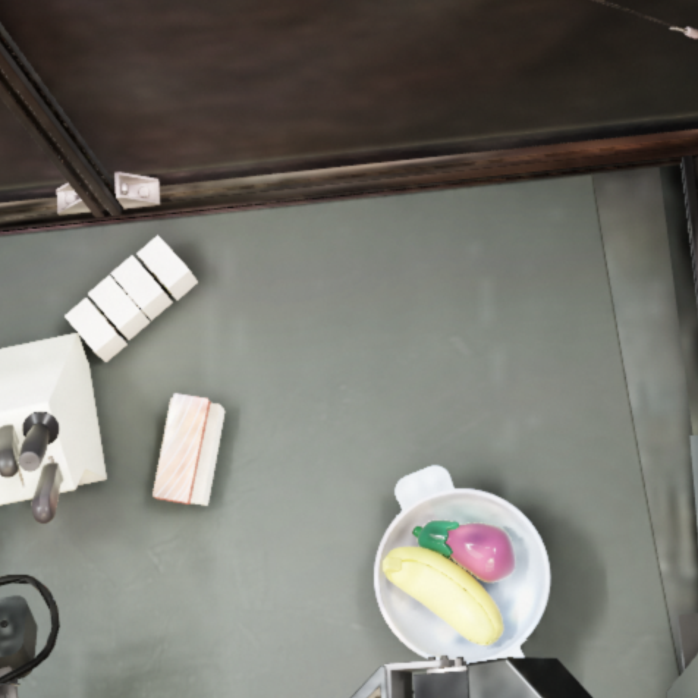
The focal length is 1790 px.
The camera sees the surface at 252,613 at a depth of 1.3 metres.
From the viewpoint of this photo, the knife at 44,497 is 1.1 metres away.
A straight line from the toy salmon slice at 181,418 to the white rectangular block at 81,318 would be 0.1 metres long.
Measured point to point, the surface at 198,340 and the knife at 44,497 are 0.2 metres apart.
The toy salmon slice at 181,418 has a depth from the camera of 1.3 metres.
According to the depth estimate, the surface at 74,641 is 1.3 metres from the camera.
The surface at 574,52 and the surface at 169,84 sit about 0.3 metres from each other.
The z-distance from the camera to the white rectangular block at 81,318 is 1.3 metres.
